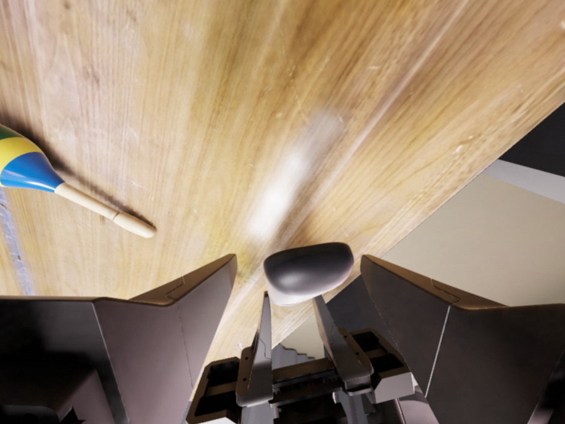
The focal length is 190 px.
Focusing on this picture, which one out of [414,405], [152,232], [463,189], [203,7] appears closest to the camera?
[203,7]

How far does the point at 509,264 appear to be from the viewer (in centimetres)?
124.4

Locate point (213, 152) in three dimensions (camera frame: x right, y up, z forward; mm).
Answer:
(-71, 60, 191)

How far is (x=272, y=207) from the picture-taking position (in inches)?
8.46

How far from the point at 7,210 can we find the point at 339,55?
45.7 centimetres

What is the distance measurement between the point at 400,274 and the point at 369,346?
0.623 feet

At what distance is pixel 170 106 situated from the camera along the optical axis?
174 millimetres

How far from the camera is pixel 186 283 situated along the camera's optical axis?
66mm

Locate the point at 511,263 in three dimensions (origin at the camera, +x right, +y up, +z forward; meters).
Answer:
(1.453, -0.328, 1.239)

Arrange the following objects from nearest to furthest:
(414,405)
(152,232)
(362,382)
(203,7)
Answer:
(203,7) → (362,382) → (152,232) → (414,405)

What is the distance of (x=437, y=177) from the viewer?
18.4cm

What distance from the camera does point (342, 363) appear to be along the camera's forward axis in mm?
157

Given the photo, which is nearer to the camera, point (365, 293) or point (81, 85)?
point (81, 85)

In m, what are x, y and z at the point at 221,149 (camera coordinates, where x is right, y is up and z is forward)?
(-0.062, 0.062, 0.189)

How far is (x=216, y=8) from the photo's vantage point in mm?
140

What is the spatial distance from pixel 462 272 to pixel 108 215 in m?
1.840

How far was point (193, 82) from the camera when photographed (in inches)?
6.43

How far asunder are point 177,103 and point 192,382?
0.665ft

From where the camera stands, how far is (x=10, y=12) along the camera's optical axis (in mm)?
151

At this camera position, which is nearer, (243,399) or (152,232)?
(243,399)

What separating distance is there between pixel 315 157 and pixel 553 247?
186.8 centimetres

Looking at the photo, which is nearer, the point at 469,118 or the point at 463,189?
the point at 469,118

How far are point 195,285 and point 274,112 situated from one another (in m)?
0.156
